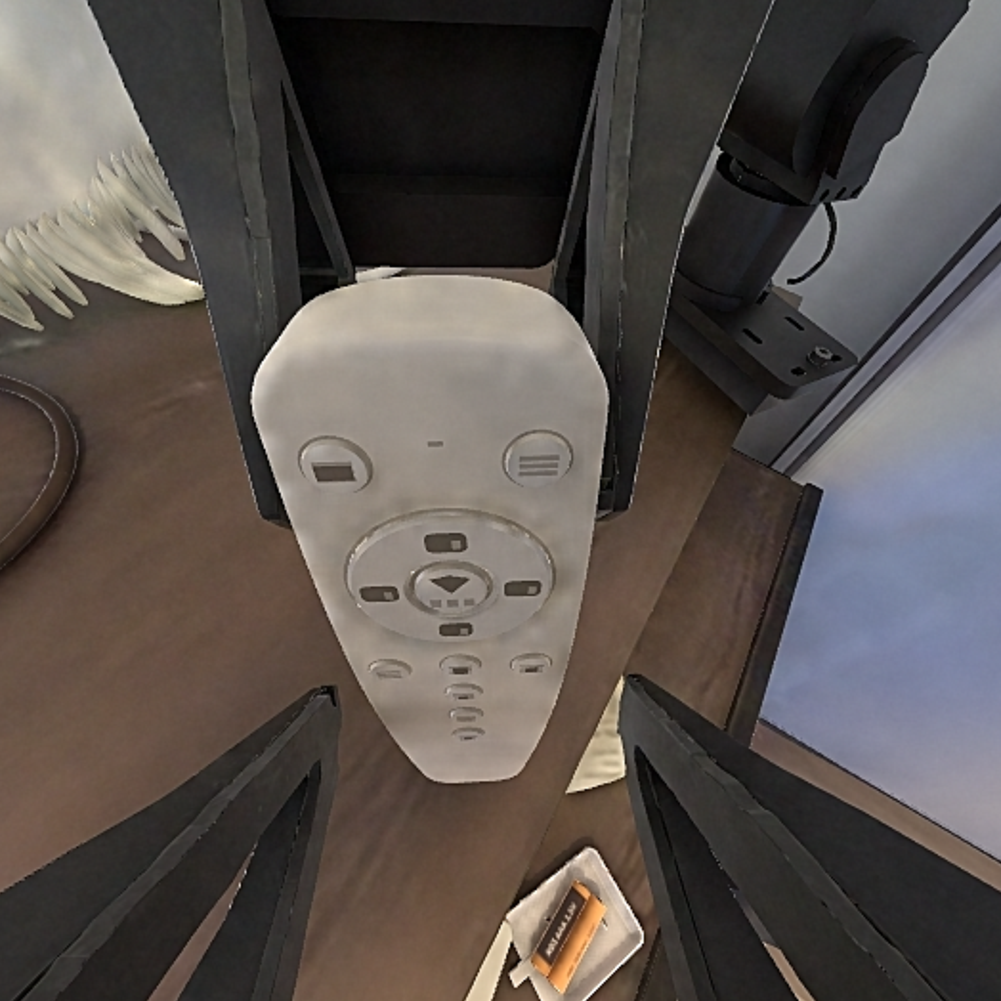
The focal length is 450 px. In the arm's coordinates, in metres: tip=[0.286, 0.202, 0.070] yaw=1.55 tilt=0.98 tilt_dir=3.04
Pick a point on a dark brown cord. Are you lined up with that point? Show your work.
Dark brown cord: at (16, 541)
Going straight down, the gripper lands at: (472, 717)
Offset right in the image ~ -0.190 m
Offset up in the image ~ 0.084 m
Image right, in the arm's axes = (cos(yaw), sin(yaw)) = (cos(1.55), sin(1.55)) = (0.021, 1.000)
Image up, in the arm's axes = (-sin(yaw), cos(yaw)) = (-1.000, 0.021)
Move = offset right * image right + offset up * image up = -0.190 * (0.021, 1.000) + 0.084 * (-1.000, 0.021) = (-0.088, -0.188) m
Goal = tip + move = (0.286, 0.202) + (-0.088, -0.188) = (0.198, 0.014) m
Distance to move = sqrt((-0.088)**2 + (-0.188)**2) = 0.208 m
Lined up (within 0.02 m)? 0.208 >= 0.02, so no
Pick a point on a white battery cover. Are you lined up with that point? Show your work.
White battery cover: at (528, 929)
Going straight down, the gripper lands at: (472, 717)
Offset right in the image ~ 0.048 m
Offset up in the image ~ -0.077 m
Image right, in the arm's axes = (cos(yaw), sin(yaw)) = (cos(1.55), sin(1.55)) = (0.021, 1.000)
Image up, in the arm's axes = (-sin(yaw), cos(yaw)) = (-1.000, 0.021)
Move = offset right * image right + offset up * image up = 0.048 * (0.021, 1.000) + (-0.077) * (-1.000, 0.021) = (0.078, 0.046) m
Goal = tip + move = (0.286, 0.202) + (0.078, 0.046) = (0.364, 0.248) m
Distance to move = sqrt(0.078**2 + 0.046**2) = 0.091 m
Lined up (within 0.02 m)? 0.091 >= 0.02, so no
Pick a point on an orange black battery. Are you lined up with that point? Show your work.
Orange black battery: at (595, 915)
Going straight down, the gripper lands at: (472, 717)
Offset right in the image ~ 0.082 m
Offset up in the image ~ -0.071 m
Image right, in the arm's axes = (cos(yaw), sin(yaw)) = (cos(1.55), sin(1.55)) = (0.021, 1.000)
Image up, in the arm's axes = (-sin(yaw), cos(yaw)) = (-1.000, 0.021)
Move = offset right * image right + offset up * image up = 0.082 * (0.021, 1.000) + (-0.071) * (-1.000, 0.021) = (0.073, 0.081) m
Goal = tip + move = (0.286, 0.202) + (0.073, 0.081) = (0.359, 0.283) m
Distance to move = sqrt(0.073**2 + 0.081**2) = 0.109 m
Lined up (within 0.02 m)? 0.109 >= 0.02, so no
